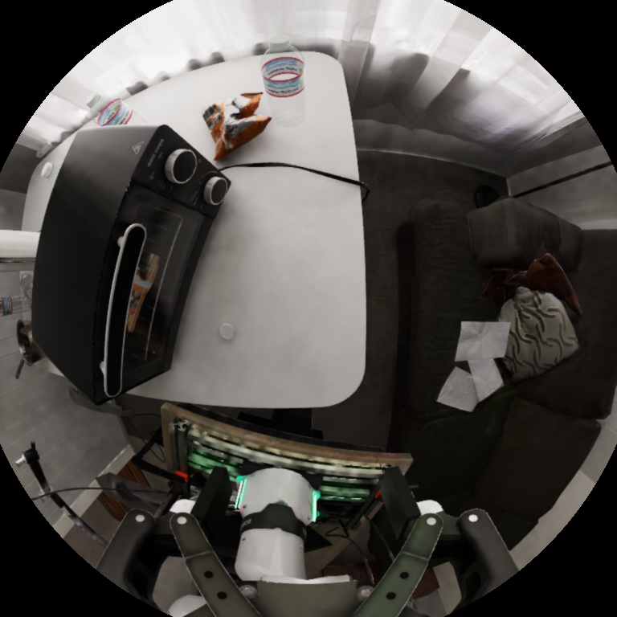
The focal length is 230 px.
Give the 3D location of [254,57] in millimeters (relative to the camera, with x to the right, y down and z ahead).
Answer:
(-127, -588, 302)

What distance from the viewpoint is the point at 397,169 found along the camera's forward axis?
40.54 inches

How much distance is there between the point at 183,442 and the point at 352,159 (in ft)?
2.123

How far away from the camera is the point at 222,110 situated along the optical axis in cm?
28.0

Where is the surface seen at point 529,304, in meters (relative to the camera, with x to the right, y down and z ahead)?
(0.807, -0.016, 0.577)

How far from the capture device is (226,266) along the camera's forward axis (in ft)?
1.229

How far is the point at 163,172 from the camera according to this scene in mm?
195

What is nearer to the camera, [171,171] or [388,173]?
[171,171]

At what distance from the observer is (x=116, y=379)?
19.7cm

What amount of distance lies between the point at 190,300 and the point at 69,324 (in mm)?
223

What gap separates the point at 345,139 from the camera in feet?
1.118

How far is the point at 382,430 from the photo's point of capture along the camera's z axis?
1.241m

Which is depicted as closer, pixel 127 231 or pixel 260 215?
pixel 127 231

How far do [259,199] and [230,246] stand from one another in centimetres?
9.4

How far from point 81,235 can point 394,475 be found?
35.5 centimetres

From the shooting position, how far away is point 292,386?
40.4 cm

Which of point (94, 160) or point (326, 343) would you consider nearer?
point (94, 160)

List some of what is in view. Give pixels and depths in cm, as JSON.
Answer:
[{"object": "black power cord", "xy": [278, 165], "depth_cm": 30.4}, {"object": "toaster oven", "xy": [97, 291], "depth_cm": 17.4}, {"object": "water bottle", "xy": [286, 61], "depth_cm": 17.2}, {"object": "orange snack bag", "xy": [241, 125], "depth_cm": 28.8}]
